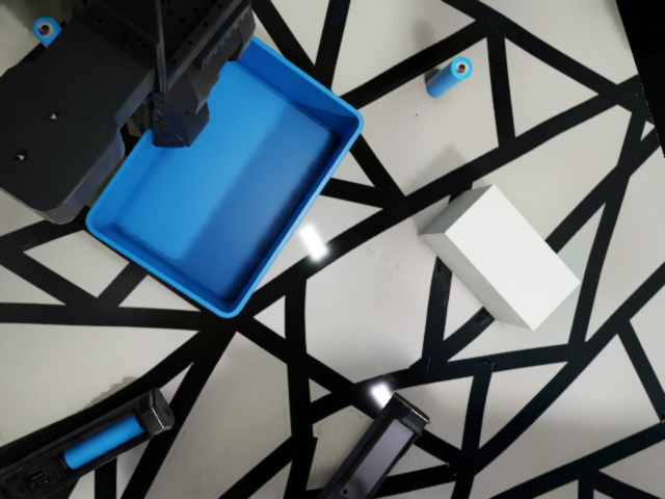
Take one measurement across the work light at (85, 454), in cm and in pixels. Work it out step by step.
Physical size ≈ 3.6 cm
Edges: (73, 431), (94, 469)
Size in the image = √((94 - 73)² + (469 - 431)²) = 43 px
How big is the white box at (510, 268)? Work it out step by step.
Physical size ≈ 12.6 cm
Edges: (450, 202), (550, 312)
Size in the image = √((550 - 450)² + (312 - 202)²) = 149 px
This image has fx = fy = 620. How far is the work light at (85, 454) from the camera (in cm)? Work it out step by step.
Depth = focal length × physical size / size in the image = 620 × 3.6 / 43 = 51.9 cm
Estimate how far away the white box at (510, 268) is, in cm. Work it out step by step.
Depth = focal length × physical size / size in the image = 620 × 12.6 / 149 = 52.4 cm
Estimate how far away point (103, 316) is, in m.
0.528
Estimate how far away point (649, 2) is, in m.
0.706
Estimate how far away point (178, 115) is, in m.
0.395
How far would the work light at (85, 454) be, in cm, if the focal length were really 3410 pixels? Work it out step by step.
Depth = focal length × physical size / size in the image = 3410 × 3.6 / 43 = 285.5 cm
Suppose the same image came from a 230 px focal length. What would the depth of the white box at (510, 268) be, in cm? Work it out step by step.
Depth = focal length × physical size / size in the image = 230 × 12.6 / 149 = 19.4 cm
